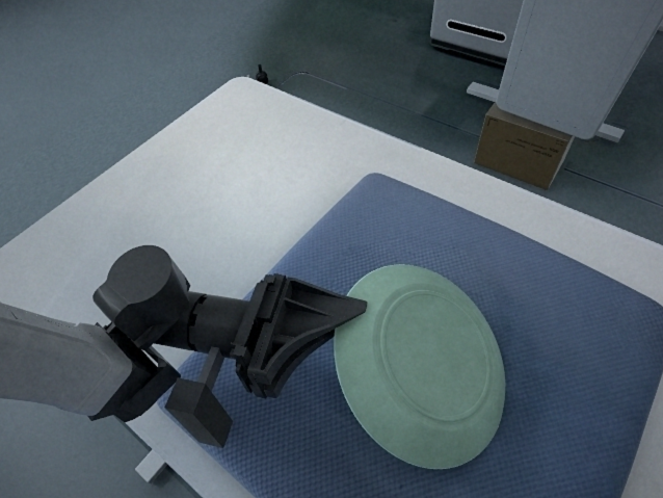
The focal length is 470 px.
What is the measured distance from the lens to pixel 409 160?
2.589 feet

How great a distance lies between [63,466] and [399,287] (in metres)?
1.355

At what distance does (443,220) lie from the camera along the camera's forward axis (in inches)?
25.37

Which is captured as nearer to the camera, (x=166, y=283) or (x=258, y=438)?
(x=166, y=283)

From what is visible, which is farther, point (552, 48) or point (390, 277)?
point (552, 48)

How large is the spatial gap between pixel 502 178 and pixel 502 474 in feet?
5.488

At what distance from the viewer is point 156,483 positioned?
52.24 inches

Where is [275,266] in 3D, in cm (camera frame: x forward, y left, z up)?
(62.0, 7.3, -2.3)

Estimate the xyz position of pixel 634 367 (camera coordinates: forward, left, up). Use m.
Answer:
(0.515, -0.319, -0.124)

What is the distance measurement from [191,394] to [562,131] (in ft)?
5.584

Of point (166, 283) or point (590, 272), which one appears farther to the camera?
point (590, 272)

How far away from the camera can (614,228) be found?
68.7cm

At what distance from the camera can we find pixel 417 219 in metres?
0.647

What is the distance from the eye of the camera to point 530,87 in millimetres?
1659

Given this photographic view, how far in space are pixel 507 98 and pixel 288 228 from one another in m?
1.351

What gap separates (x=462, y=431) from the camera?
44.2 cm

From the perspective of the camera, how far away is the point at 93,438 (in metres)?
1.407
